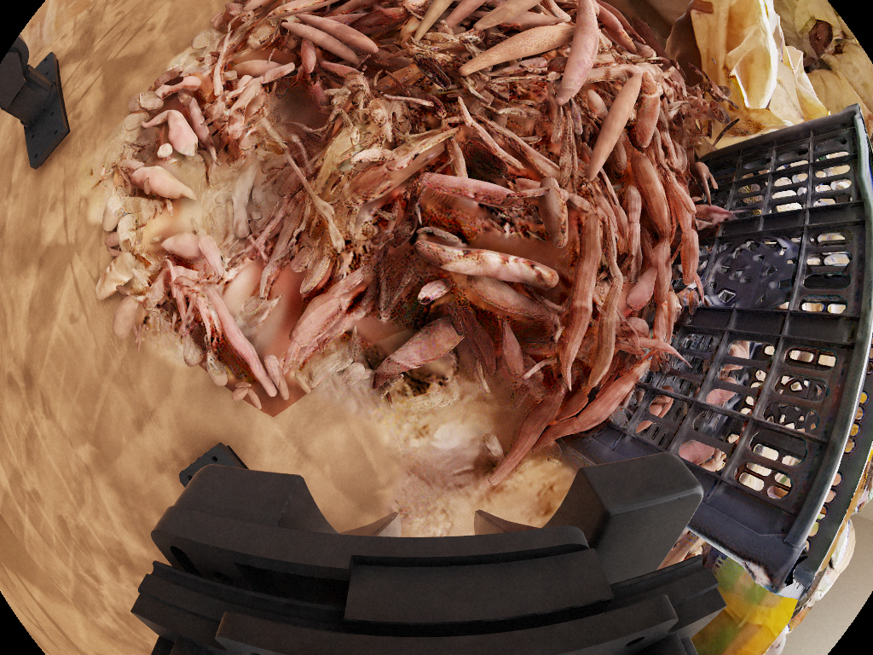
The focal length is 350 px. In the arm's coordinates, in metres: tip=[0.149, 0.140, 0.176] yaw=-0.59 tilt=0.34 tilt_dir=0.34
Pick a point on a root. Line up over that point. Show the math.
Root: pixel (239, 338)
Going straight down, the gripper lands at: (393, 406)
Gap right in the image ≈ -0.136 m
Gap up in the image ≈ 0.070 m
Image right, in the arm's axes = (cos(yaw), sin(yaw)) = (cos(-0.59), sin(-0.59)) = (0.831, -0.556)
Image up, in the arm's axes = (-sin(yaw), cos(yaw)) = (0.556, 0.831)
Move = gap right * image right + gap up * image up = -0.136 * (0.831, -0.556) + 0.070 * (0.556, 0.831) = (-0.074, 0.134) m
New position = tip + move = (0.149, 0.140) + (-0.074, 0.134) = (0.075, 0.274) m
Distance to move = sqrt((-0.074)^2 + 0.134^2) = 0.153 m
Lined up before moving (within 0.02 m)? 0.153 >= 0.02, so no
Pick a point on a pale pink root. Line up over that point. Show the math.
Pale pink root: pixel (582, 46)
Going straight down, the gripper lands at: (393, 406)
Gap right in the image ≈ 0.132 m
Gap up in the image ≈ 0.299 m
Image right, in the arm's axes = (cos(yaw), sin(yaw)) = (cos(-0.59), sin(-0.59)) = (0.831, -0.556)
Image up, in the arm's axes = (-sin(yaw), cos(yaw)) = (0.556, 0.831)
Move = gap right * image right + gap up * image up = 0.132 * (0.831, -0.556) + 0.299 * (0.556, 0.831) = (0.276, 0.175) m
New position = tip + move = (0.149, 0.140) + (0.276, 0.175) = (0.425, 0.315) m
Distance to move = sqrt(0.276^2 + 0.175^2) = 0.327 m
Lined up before moving (within 0.02 m)? 0.327 >= 0.02, so no
